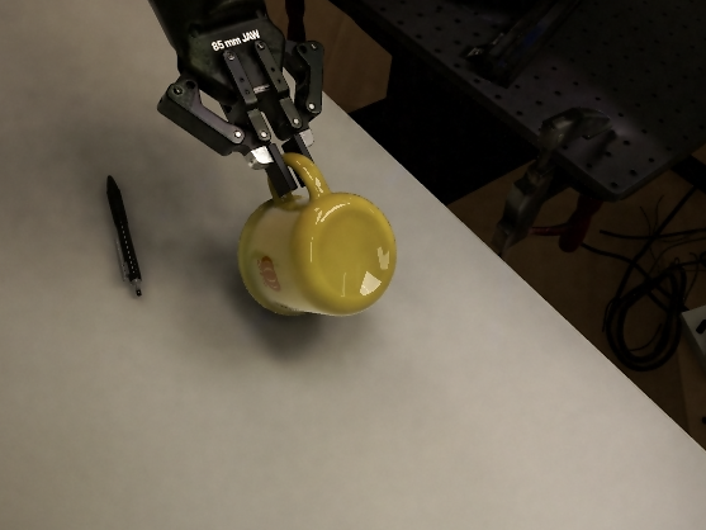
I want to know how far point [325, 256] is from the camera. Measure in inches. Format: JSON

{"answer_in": 18.7}

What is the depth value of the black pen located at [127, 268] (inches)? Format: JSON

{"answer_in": 22.2}

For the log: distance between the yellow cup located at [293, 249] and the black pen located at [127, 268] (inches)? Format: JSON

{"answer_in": 6.8}

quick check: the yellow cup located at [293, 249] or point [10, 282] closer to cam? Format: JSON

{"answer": "yellow cup located at [293, 249]"}

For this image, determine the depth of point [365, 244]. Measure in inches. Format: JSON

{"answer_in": 19.5}

